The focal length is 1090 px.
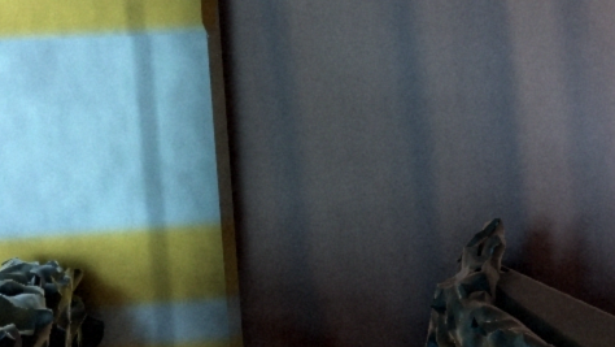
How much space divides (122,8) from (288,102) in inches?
0.68

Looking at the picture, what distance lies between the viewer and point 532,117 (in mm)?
102

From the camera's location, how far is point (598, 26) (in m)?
0.101

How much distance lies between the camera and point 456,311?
0.078m

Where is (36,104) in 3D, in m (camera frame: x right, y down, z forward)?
(-0.024, -0.006, 0.095)

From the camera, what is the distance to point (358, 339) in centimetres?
10.3

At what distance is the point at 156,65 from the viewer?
0.312 ft

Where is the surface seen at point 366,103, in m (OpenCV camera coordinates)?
(0.005, -0.006, 0.100)

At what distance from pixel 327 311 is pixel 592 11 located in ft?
0.120

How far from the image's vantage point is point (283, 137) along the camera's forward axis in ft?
0.328

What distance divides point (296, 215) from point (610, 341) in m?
0.039

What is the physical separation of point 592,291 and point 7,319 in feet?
0.186

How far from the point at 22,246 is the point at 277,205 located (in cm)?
2.3

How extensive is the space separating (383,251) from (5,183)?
0.115 feet

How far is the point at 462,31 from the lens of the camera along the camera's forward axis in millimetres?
100

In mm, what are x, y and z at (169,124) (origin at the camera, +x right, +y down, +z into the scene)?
(-12, -4, 96)

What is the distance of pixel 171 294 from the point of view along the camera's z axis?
9.8cm

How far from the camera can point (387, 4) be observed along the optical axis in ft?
0.325
